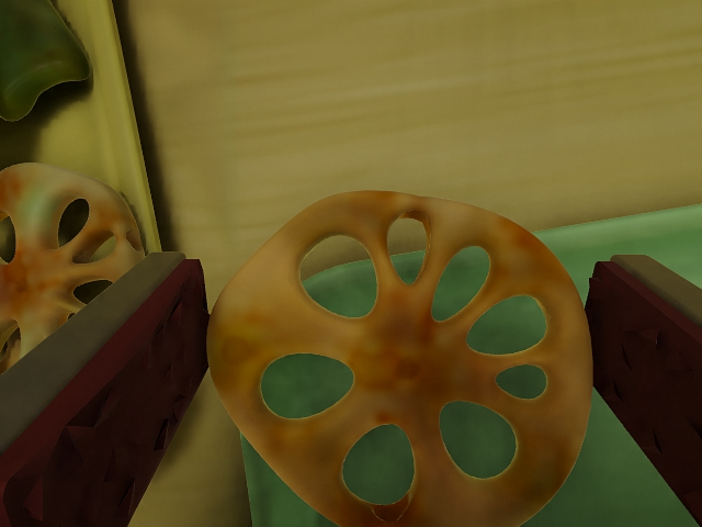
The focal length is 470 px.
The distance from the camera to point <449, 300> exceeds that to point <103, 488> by 7 cm.
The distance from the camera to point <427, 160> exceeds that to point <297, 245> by 5 cm.
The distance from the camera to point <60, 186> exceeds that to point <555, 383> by 4 cm.
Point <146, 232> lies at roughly 11 cm from the camera.
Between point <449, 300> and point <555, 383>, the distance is 5 cm.
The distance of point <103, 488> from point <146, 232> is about 8 cm.
